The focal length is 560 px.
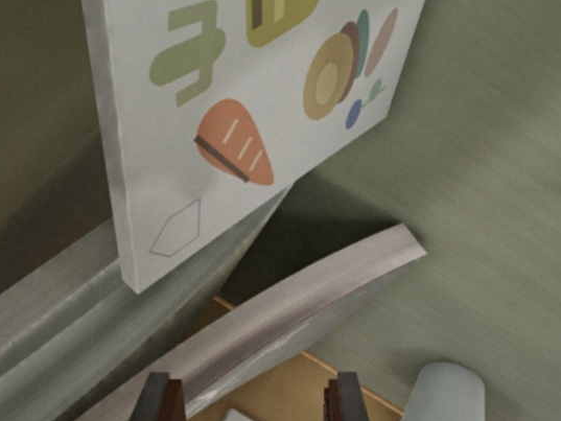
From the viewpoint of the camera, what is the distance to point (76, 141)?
0.258m

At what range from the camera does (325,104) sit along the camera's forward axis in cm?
21.7

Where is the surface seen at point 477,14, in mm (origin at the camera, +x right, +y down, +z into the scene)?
(81, -81, 228)

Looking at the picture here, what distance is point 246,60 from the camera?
0.528 ft

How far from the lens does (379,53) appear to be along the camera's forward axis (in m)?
0.227

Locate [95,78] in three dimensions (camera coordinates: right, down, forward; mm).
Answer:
(-43, -31, 132)

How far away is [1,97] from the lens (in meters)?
0.175

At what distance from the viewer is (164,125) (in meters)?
0.150

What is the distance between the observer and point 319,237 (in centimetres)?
35.9

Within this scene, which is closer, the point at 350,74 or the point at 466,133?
the point at 350,74

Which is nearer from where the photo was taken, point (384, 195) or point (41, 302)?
point (41, 302)

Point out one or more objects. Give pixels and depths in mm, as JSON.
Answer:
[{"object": "spiky succulent", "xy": [448, 416], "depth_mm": 361}]

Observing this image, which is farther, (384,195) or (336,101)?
(384,195)

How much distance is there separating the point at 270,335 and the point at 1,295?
109mm

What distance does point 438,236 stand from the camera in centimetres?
31.9

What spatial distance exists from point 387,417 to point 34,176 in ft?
1.132

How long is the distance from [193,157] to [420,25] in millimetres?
129
